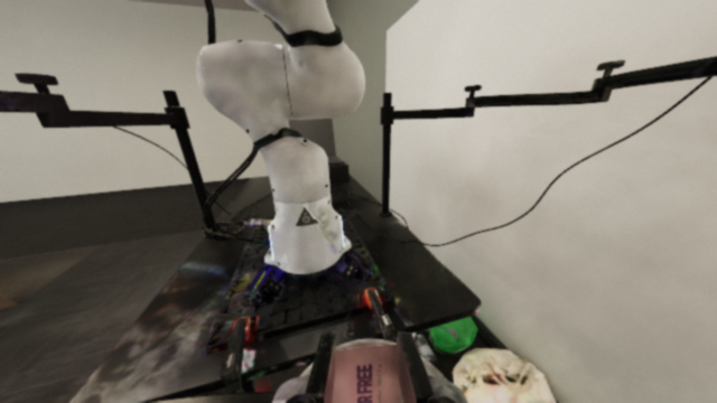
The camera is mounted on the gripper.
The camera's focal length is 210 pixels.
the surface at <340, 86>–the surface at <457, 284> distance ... 423 millimetres
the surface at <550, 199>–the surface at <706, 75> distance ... 591 millimetres
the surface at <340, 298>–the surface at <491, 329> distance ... 1204 millimetres
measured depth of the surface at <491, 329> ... 1157 millimetres
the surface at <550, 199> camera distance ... 795 millimetres
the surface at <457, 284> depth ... 423 millimetres
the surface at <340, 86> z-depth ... 324 millimetres
